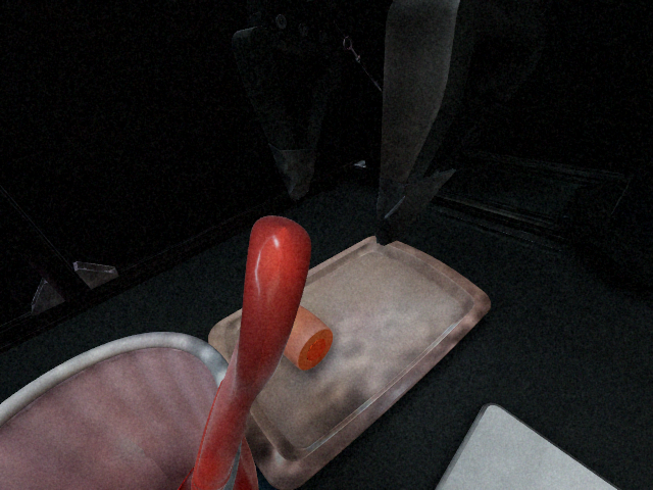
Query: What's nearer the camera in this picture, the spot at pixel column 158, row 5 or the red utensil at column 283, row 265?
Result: The red utensil at column 283, row 265
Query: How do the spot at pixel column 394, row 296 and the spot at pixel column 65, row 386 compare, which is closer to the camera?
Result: The spot at pixel column 65, row 386
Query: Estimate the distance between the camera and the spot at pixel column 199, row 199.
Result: 37.2 cm
